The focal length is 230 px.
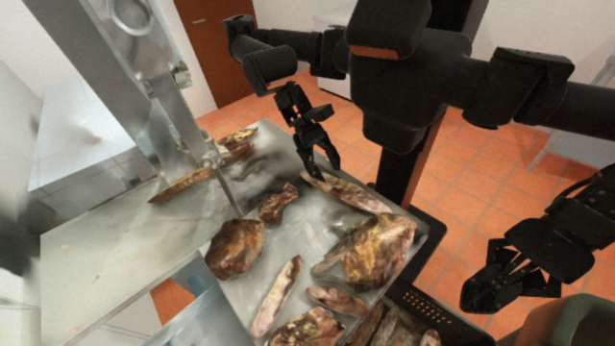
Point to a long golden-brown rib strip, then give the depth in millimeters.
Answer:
(185,183), 778 millimeters

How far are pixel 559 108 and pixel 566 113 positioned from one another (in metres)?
0.016

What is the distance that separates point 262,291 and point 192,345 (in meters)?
0.236

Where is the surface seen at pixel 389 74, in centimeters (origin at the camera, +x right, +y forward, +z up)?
(19.5, 53.9, 23.4)

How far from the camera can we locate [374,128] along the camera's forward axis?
714mm

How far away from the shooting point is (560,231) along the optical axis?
0.904 feet

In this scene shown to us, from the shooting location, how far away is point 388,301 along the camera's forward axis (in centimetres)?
91.5

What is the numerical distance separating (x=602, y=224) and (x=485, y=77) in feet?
1.146

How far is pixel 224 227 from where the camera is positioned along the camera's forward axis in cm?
60.4

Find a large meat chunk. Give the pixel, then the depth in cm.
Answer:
(394, 234), 52.2 cm

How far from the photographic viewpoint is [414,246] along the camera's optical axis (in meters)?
0.576

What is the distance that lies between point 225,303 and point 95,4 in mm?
662

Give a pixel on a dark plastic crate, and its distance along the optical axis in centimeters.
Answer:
[461, 326], 72.3 centimeters

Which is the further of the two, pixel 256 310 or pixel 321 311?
pixel 256 310

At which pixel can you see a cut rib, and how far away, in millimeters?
[348,192], 677 millimeters

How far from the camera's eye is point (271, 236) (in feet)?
2.074

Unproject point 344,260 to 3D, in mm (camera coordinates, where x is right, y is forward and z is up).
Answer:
(81, 499, -193)

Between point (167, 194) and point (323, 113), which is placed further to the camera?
point (167, 194)

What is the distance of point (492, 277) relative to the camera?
324 millimetres

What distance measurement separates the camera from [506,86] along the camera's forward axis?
41.8 centimetres

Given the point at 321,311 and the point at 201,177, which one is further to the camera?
the point at 201,177
